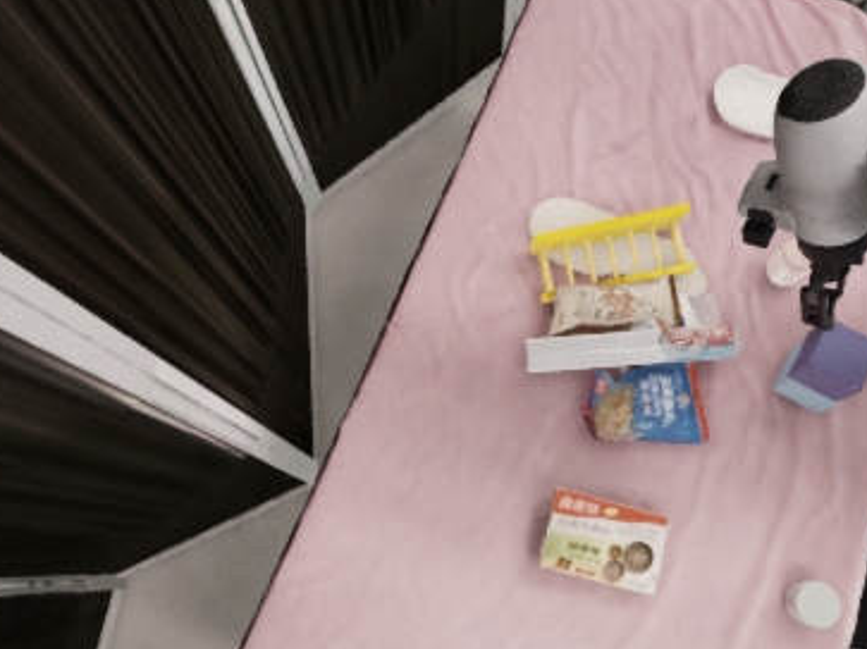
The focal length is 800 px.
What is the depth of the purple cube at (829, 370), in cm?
105.6
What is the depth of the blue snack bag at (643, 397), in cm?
108.1
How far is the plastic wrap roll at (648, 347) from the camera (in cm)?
107.4
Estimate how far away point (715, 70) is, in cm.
127.8
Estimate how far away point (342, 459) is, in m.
1.088
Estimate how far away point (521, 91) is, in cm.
126.3
